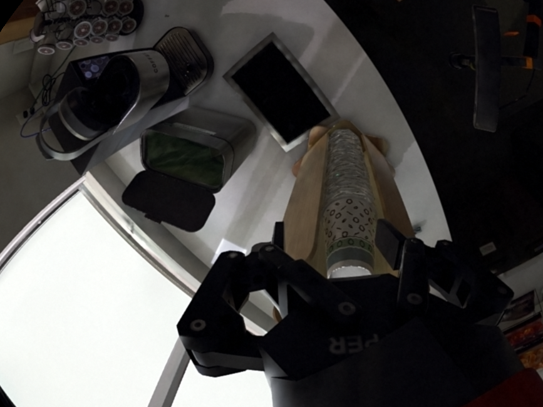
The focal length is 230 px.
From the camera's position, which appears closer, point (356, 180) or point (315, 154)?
point (356, 180)

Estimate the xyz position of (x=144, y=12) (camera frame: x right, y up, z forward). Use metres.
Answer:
(-0.406, 0.605, 0.485)

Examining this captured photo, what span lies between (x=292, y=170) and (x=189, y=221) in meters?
0.326

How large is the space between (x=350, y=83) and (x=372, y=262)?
46.6 cm

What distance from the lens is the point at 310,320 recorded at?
0.072 meters

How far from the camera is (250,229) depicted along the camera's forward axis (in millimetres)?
882

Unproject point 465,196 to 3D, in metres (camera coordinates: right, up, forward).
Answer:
(1.442, 0.075, 1.314)

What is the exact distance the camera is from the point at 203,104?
64.1cm

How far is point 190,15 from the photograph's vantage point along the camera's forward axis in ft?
1.590

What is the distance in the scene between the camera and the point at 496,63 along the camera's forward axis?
5.87 inches

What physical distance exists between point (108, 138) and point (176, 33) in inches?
13.47

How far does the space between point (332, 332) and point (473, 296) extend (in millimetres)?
65

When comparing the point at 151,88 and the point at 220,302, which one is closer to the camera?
the point at 220,302

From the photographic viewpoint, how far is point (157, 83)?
1.252ft

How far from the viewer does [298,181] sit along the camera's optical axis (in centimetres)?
48.7

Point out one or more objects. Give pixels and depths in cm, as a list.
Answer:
- black coffee pod carousel (136, 12): 47.1 cm
- silver bin (190, 188): 53.1 cm
- coffeemaker drip tray (183, 51): 51.6 cm

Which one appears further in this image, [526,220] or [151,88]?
[526,220]

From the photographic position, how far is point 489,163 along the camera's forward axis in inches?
46.07
